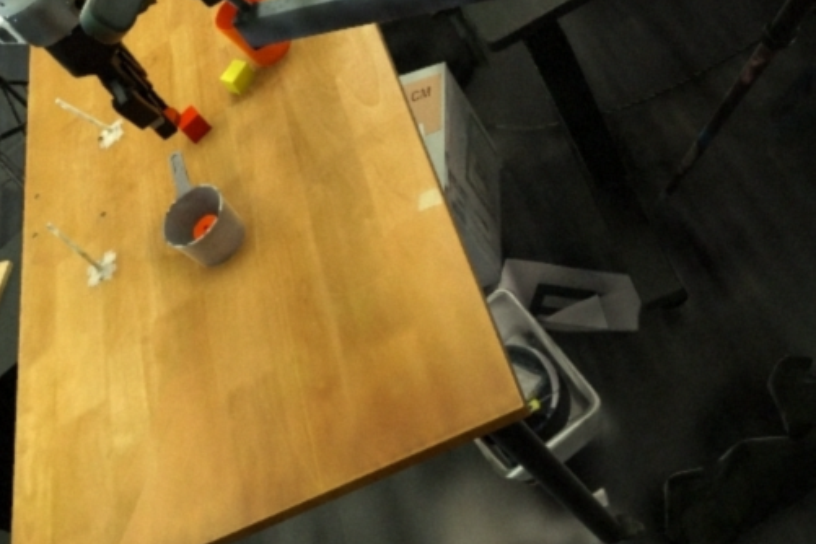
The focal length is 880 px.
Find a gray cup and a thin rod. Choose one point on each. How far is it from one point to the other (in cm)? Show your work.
Gray cup: pixel (181, 215), depth ~ 106.9 cm
Thin rod: pixel (100, 269), depth ~ 116.3 cm
Gap in the image plane ~ 13.5 cm
Depth gap = 116.3 - 106.9 = 9.4 cm
Straight-line distance = sqrt(gap in the image plane**2 + depth gap**2) = sqrt(13.5**2 + 9.4**2) = 16.5 cm
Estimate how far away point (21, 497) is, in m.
1.041
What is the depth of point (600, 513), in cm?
123.0
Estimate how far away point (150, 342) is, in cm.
105.2
